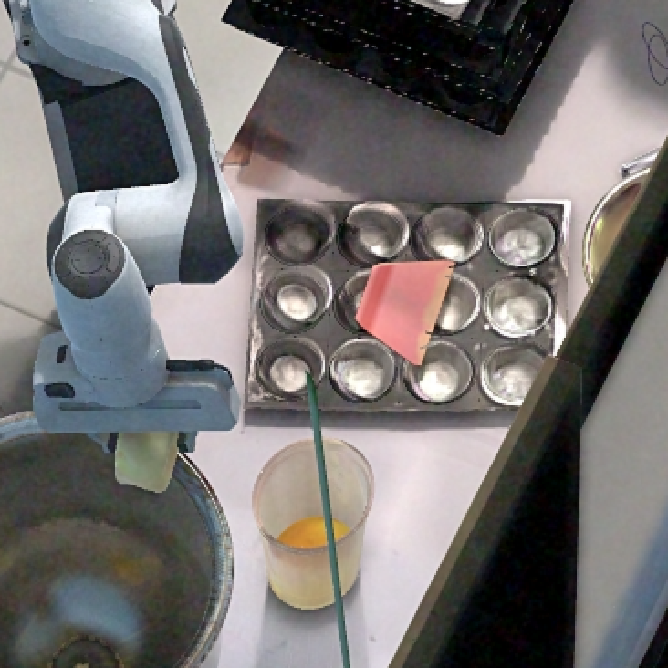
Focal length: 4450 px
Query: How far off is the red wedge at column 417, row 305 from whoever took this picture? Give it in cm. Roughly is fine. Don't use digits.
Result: four hundred eighty-four centimetres
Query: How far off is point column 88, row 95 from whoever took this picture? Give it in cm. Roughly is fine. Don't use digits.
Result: four hundred ninety-nine centimetres
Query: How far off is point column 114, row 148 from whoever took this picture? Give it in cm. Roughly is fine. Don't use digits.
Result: five hundred twelve centimetres
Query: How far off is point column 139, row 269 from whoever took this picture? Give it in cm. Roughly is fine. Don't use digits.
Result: four hundred twenty-seven centimetres
